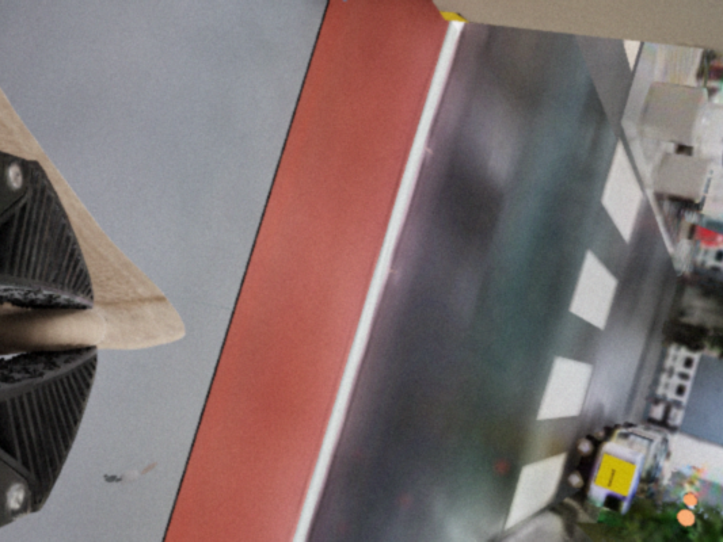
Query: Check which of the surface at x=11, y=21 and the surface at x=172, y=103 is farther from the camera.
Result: The surface at x=172, y=103.
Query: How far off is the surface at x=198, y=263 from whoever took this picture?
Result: About 6.6 feet.
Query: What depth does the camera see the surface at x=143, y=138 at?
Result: About 5.7 feet.
